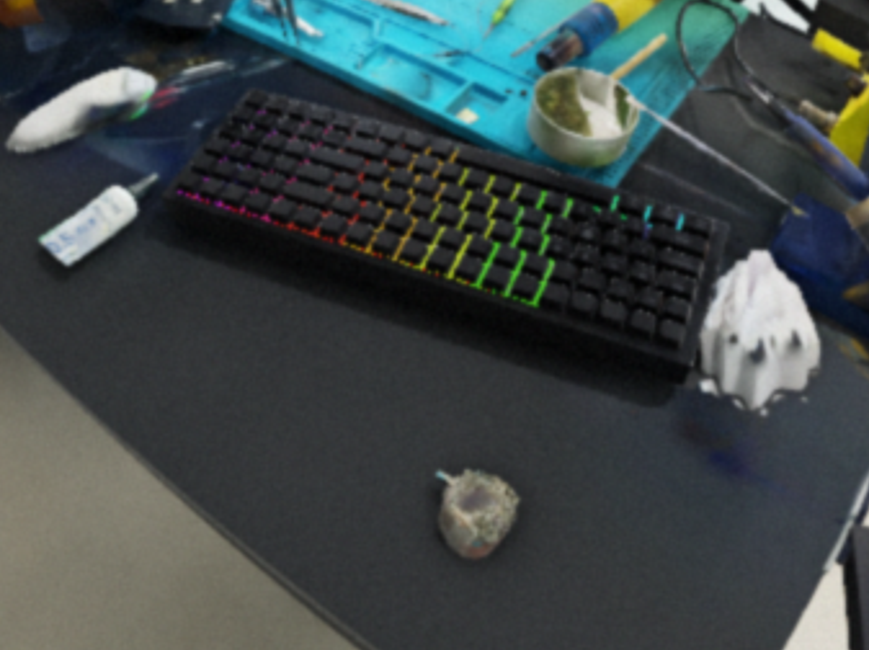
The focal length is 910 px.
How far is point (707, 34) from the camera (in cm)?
75.9
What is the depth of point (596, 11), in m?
0.72
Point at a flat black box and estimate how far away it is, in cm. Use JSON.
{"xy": [168, 19], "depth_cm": 74.9}
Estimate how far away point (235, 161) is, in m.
0.63
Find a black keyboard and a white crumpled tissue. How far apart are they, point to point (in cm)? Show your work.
Black keyboard: pixel (408, 202), depth ~ 60.9 cm
White crumpled tissue: pixel (743, 352), depth ~ 55.6 cm
Offset across the image ~ 23.7 cm
Depth offset = 60.9 - 55.6 = 5.3 cm
Straight-line distance = sqrt(offset across the image**2 + depth offset**2) = sqrt(23.7**2 + 5.3**2) = 24.3 cm
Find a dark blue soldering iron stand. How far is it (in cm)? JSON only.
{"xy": [857, 292], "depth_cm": 57.3}
